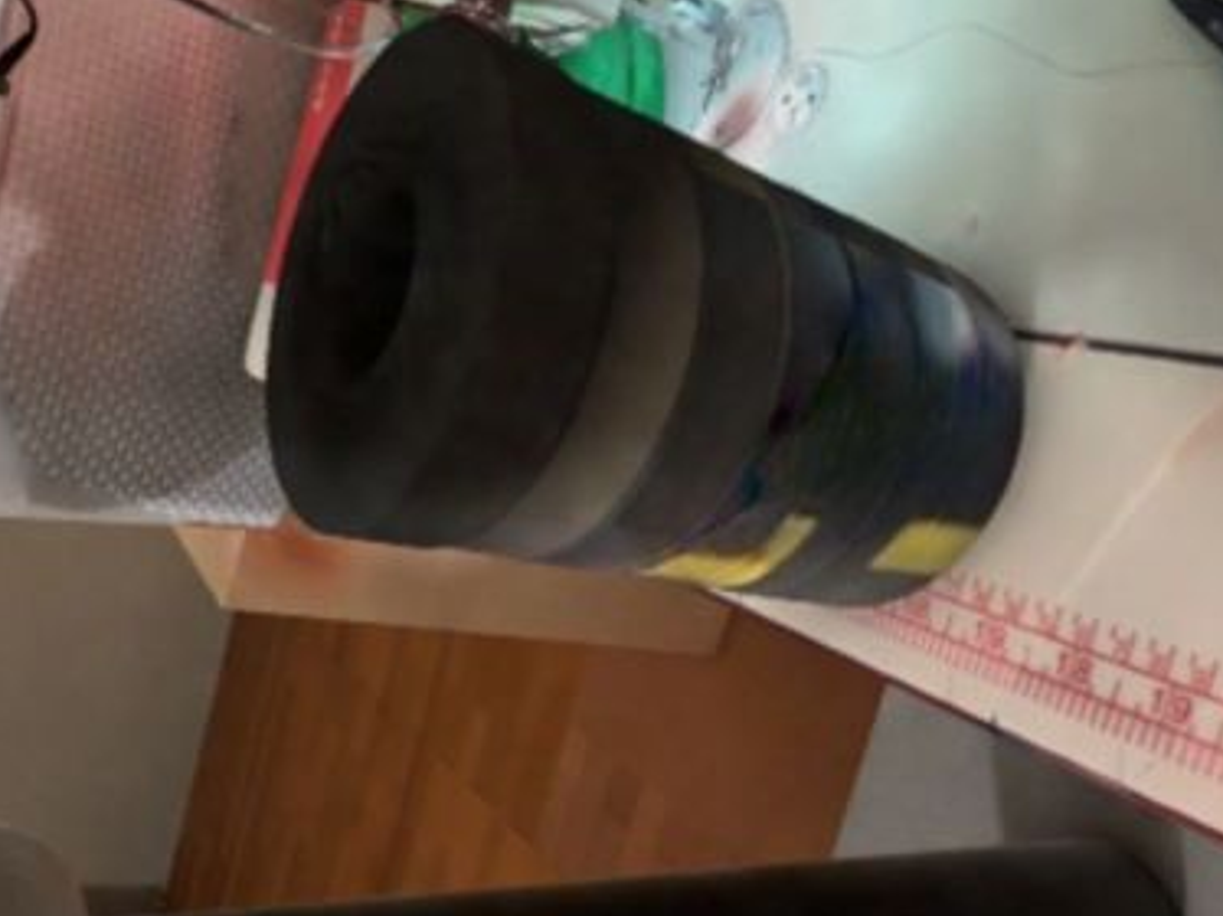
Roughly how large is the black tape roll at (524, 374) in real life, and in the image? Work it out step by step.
Actual span ≈ 19.7 cm
Opposite edges: (291, 225), (957, 559)
Apparent span = √((957 − 291)² + (559 − 225)²) = 745 px
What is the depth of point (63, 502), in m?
0.82
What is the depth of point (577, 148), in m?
0.20
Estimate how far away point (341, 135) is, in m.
0.25
